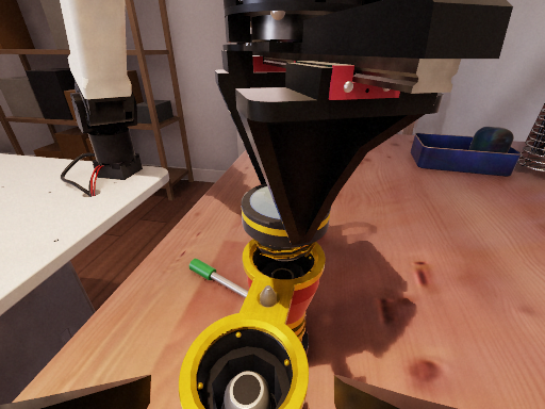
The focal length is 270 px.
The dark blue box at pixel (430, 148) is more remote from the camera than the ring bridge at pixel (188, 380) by 0.424 m.
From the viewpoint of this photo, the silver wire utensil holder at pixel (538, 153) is 0.511 m away.
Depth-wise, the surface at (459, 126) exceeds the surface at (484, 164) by 0.647 m.
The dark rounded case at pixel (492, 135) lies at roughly 0.501 m from the camera.
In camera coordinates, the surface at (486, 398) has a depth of 0.191 m.
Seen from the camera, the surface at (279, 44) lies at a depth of 0.093 m.
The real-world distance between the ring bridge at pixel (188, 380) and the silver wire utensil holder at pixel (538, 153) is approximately 0.695 m.
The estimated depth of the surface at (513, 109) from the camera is 0.837 m.
